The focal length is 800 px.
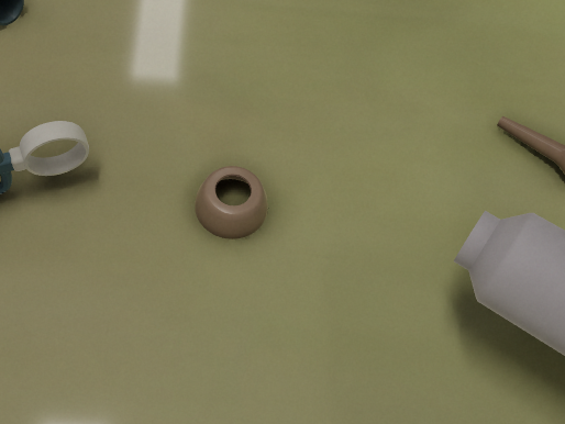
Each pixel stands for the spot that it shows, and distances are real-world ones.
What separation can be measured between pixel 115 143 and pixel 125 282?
81 mm

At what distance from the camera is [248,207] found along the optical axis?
39.6cm

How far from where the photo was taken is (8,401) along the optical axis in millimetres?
354

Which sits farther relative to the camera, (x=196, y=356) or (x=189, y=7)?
(x=189, y=7)

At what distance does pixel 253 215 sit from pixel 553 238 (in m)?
0.144

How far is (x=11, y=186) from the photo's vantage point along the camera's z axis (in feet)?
1.327

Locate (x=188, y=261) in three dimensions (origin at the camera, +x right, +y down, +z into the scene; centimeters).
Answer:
(-4.7, 2.5, 39.7)

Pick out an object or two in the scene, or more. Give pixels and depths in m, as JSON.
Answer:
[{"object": "pinkish-brown ring collar", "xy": [234, 226], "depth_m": 0.398}]

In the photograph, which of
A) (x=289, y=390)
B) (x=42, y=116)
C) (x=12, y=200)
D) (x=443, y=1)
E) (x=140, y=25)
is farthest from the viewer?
(x=443, y=1)

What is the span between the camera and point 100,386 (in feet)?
1.188

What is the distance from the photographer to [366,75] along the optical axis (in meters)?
0.468

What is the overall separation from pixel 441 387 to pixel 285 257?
0.322ft

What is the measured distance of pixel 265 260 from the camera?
0.403 m

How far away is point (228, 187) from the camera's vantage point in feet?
1.379

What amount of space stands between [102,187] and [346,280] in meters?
0.134

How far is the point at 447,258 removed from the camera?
0.417m

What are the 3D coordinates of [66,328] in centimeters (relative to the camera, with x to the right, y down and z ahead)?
(-10.1, 5.5, 37.3)

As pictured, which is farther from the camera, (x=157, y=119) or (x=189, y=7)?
(x=189, y=7)
